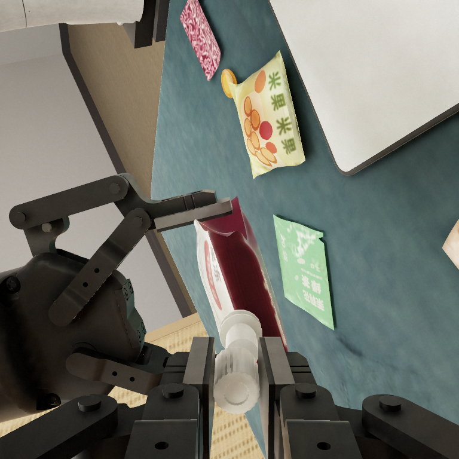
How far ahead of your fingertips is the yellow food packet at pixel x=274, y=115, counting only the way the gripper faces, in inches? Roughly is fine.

About 12 in.

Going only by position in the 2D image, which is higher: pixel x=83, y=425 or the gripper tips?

The gripper tips are higher in the 2D image.

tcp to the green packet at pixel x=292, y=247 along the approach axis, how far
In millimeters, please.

That'd be 355 mm.

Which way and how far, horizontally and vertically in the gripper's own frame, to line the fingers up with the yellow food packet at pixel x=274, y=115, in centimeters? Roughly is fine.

Go 4 cm right and 10 cm up.

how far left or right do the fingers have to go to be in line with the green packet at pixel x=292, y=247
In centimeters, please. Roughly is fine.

My estimate is 6 cm right.

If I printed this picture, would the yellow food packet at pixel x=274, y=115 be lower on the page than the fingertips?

No.

